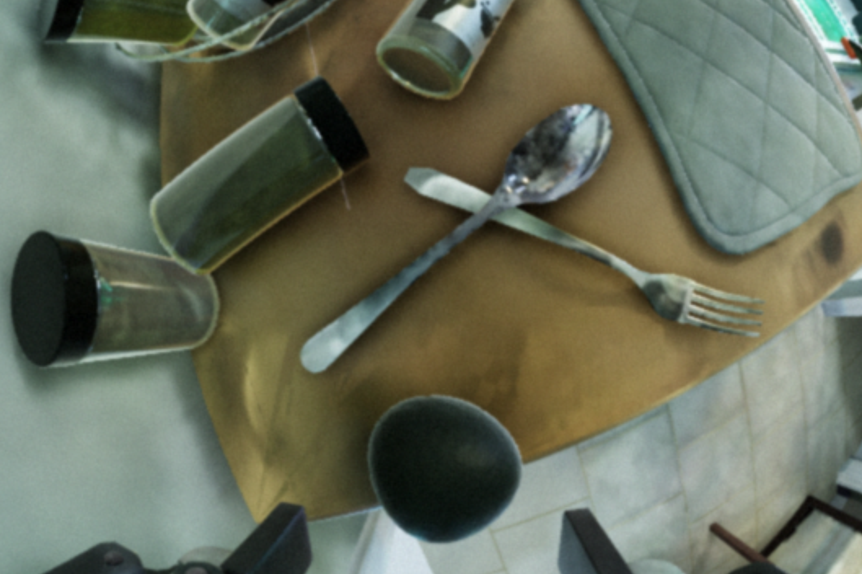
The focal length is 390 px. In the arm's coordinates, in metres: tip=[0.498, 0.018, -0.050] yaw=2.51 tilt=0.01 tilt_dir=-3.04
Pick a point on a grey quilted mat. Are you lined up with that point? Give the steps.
Grey quilted mat: pixel (758, 160)
Where the gripper would land: (435, 510)
Gap right in the picture ≈ 0.179 m
Gap up in the picture ≈ 0.143 m
Picture right, in the arm's axes = (cos(yaw), sin(yaw)) = (cos(2.51), sin(2.51)) = (-0.807, 0.590)
Picture up, in the arm's axes = (-sin(yaw), cos(yaw)) = (-0.590, -0.807)
Move = gap right × picture right + gap up × picture up = 0.179 × (-0.807, 0.590) + 0.143 × (-0.590, -0.807) = (-0.229, -0.010) m
New position = tip + move = (0.498, 0.018) + (-0.229, -0.010) = (0.269, 0.008) m
Length of the move = √((-0.229)² + (-0.010)²) = 0.229 m
Lined up (within 0.02 m)? 0.229 ≥ 0.02, so no
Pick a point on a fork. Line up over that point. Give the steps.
Fork: pixel (665, 297)
Where the gripper would land: (435, 510)
Gap right in the picture ≈ 0.106 m
Gap up in the picture ≈ 0.069 m
Picture right, in the arm's axes = (cos(yaw), sin(yaw)) = (cos(2.51), sin(2.51)) = (-0.807, 0.590)
Picture up, in the arm's axes = (-sin(yaw), cos(yaw)) = (-0.590, -0.807)
Move = gap right × picture right + gap up × picture up = 0.106 × (-0.807, 0.590) + 0.069 × (-0.590, -0.807) = (-0.126, 0.007) m
New position = tip + move = (0.498, 0.018) + (-0.126, 0.007) = (0.372, 0.025) m
Length of the move = √((-0.126)² + 0.007²) = 0.126 m
Lined up already (within 0.02 m)? 0.126 ≥ 0.02, so no
